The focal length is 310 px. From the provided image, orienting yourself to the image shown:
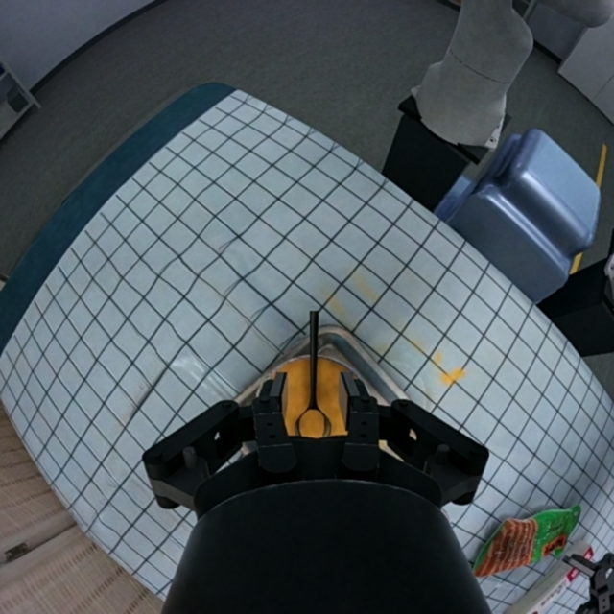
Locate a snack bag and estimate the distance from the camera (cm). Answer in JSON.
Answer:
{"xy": [540, 534], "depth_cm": 25.1}

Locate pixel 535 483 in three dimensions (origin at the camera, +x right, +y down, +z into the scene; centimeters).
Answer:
(34.0, 26.2, 31.0)

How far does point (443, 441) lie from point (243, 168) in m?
0.423

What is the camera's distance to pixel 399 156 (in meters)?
0.532

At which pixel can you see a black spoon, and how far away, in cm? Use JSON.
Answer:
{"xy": [314, 342], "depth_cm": 28.6}

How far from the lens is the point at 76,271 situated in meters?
0.373

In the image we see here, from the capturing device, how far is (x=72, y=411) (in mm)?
328

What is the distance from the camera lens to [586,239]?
1.222 ft

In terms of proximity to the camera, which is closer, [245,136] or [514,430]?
[514,430]

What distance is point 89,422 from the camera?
0.325m

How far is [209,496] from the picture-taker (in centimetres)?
7.9

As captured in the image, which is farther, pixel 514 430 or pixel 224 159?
pixel 224 159

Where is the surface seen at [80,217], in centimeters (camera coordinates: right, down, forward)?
(-37.7, -14.9, 39.4)

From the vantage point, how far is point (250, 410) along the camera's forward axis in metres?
0.145

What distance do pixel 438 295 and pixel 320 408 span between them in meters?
0.208

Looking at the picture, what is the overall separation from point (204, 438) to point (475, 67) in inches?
19.71

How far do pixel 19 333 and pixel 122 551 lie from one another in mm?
379

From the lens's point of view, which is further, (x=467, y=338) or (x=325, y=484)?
(x=467, y=338)

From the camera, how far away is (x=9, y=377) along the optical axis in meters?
0.328
